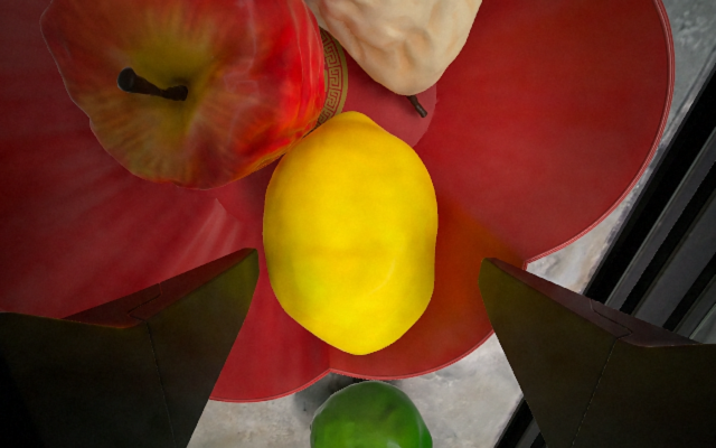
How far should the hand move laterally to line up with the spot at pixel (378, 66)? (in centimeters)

Close to 0.3 cm to the right.

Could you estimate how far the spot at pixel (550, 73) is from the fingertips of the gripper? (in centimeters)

That's about 9.4 cm.

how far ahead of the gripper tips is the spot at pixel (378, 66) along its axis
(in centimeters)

2.8 cm in the pointing direction.

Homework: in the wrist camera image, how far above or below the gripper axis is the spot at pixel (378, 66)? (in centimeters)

Looks like 6.3 cm up.

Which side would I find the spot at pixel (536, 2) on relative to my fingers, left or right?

Going by the photo, right.

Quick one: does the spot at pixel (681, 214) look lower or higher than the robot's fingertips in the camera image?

In the camera image, the spot at pixel (681, 214) appears higher than the robot's fingertips.

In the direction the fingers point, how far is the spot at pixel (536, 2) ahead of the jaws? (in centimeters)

About 2.9 cm along the axis.

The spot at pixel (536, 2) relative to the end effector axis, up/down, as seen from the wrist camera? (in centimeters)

8.2 cm up in the wrist view.

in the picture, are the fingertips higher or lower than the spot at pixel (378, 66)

In the picture, the fingertips appear lower than the spot at pixel (378, 66).

